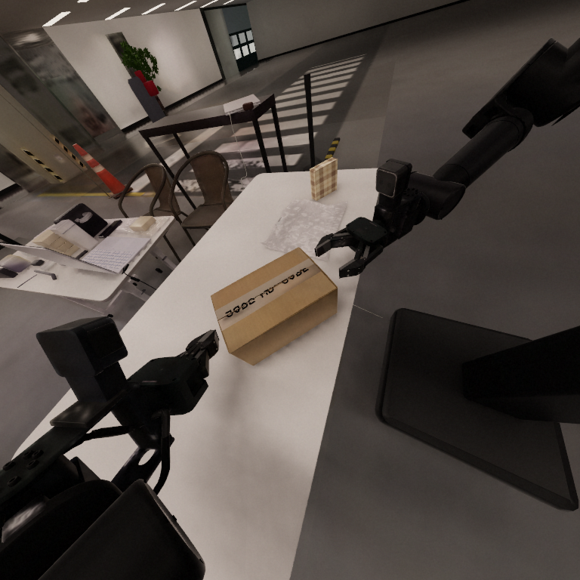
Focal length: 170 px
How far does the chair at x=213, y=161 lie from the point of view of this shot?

About 58.0 inches

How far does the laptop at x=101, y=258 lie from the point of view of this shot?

About 36.0 inches

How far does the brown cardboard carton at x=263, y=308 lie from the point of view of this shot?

About 12.5 inches

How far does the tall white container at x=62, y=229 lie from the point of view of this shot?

About 35.6 inches

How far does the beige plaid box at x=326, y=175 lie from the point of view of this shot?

About 23.7 inches

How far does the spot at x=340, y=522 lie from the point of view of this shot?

About 28.9 inches

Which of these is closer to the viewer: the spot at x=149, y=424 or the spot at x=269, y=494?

The spot at x=149, y=424

